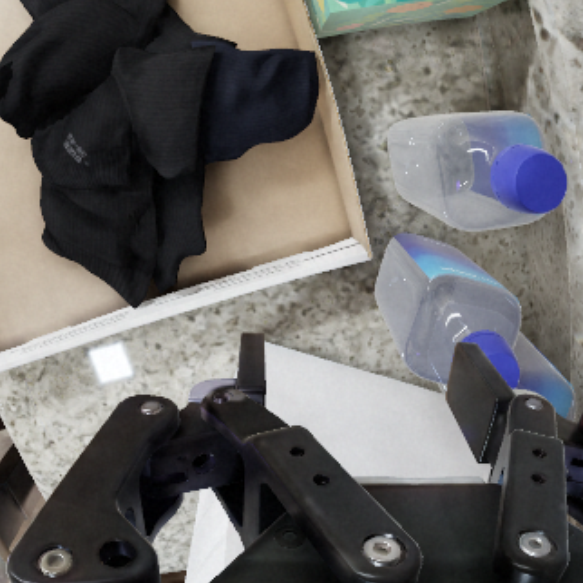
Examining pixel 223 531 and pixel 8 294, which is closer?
pixel 223 531

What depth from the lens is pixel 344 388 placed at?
0.397 m

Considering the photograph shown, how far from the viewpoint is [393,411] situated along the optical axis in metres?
0.390

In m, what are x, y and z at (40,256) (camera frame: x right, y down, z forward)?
(-0.192, -0.032, 0.391)

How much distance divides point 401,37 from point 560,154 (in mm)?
144

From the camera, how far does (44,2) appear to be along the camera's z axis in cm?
32.2

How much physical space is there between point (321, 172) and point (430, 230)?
3.62 inches

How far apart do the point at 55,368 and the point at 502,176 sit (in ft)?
1.214

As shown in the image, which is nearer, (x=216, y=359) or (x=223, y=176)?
(x=223, y=176)

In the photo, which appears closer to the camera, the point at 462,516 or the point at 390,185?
the point at 462,516

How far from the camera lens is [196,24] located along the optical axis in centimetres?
34.9

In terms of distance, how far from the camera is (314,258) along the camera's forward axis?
382 millimetres

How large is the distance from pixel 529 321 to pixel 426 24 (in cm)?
24.7

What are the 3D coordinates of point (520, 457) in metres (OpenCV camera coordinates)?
(0.045, 0.031, 0.095)

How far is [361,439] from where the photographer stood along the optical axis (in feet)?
1.112

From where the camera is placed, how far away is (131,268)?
377 mm

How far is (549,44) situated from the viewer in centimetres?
26.2

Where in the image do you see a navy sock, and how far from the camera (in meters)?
(252, 91), 0.318 meters

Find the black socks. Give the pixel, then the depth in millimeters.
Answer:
[66,49], 302 millimeters
